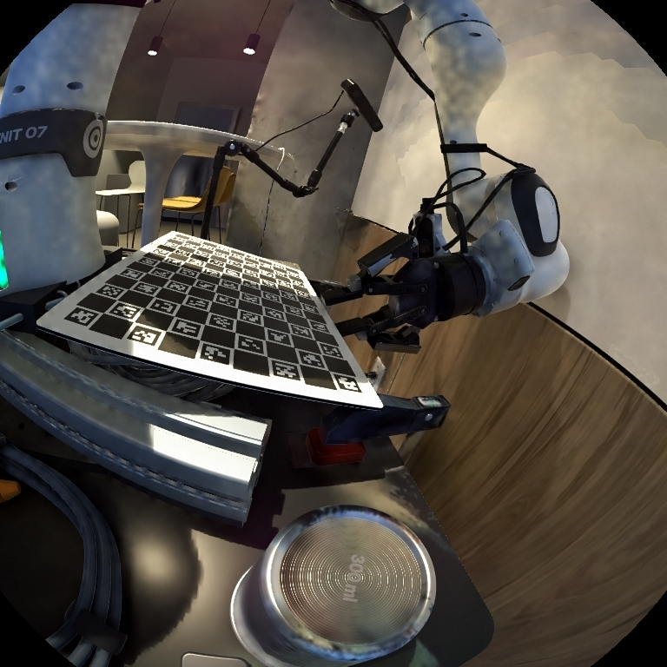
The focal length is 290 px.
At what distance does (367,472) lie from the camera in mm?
184

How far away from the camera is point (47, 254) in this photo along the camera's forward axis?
0.14 meters

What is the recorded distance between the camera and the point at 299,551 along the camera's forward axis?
6.7 centimetres

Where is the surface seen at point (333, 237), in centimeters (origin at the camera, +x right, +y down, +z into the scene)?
(-0.2, -52.3, 152.2)

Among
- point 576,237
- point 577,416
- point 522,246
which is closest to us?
point 522,246

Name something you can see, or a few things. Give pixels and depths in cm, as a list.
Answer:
- cable coil (103, 563): 6.6 cm
- round metal can (280, 611): 4.7 cm
- checkerboard calibration board (179, 314): 16.2 cm

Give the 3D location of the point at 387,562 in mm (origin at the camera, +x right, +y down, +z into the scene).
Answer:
(17, 70, 68)

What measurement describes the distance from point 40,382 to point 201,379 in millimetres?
105

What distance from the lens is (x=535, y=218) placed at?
10.23 inches

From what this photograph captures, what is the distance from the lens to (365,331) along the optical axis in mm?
304

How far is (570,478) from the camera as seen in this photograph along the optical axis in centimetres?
28.0

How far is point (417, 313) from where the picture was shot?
299 mm

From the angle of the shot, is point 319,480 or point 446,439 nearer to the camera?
point 319,480

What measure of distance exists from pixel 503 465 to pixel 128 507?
1.716ft

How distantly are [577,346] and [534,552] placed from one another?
1.086ft

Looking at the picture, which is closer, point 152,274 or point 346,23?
point 152,274

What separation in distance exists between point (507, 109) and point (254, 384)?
73.1 cm

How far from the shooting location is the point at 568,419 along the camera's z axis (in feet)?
1.02
